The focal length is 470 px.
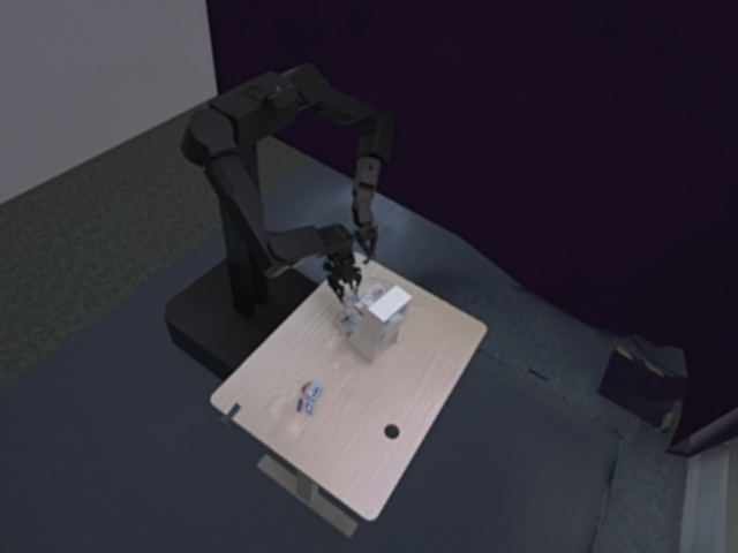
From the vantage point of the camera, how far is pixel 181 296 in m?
2.214

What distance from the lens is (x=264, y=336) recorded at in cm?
213.0

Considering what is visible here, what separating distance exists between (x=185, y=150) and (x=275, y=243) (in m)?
0.358

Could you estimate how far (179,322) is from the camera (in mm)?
2125

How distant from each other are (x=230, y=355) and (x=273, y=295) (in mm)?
373

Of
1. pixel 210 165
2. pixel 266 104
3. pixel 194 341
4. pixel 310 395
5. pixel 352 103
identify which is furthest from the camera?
pixel 194 341

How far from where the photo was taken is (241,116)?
4.205 ft

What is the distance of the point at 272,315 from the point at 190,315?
36.7 centimetres

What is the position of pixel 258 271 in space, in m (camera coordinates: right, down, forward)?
(-0.479, -0.023, 2.050)

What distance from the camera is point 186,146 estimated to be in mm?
1255

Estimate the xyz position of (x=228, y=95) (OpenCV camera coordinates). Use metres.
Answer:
(-0.397, -0.514, 1.335)

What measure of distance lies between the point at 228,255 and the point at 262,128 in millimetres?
683

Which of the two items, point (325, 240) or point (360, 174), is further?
point (360, 174)

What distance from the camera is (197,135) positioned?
121.3 centimetres

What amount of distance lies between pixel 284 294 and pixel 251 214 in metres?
1.089

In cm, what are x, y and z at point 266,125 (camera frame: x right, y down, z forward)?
(-30.1, -44.7, 139.0)

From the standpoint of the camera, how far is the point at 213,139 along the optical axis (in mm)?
1234

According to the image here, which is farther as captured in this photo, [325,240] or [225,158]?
[325,240]

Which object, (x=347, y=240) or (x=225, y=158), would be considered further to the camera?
(x=347, y=240)

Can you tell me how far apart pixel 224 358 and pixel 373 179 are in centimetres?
100.5

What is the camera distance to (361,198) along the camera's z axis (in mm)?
1709

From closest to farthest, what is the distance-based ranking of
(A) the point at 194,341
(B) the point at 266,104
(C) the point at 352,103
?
(B) the point at 266,104, (C) the point at 352,103, (A) the point at 194,341

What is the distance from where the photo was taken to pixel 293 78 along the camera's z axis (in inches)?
57.06
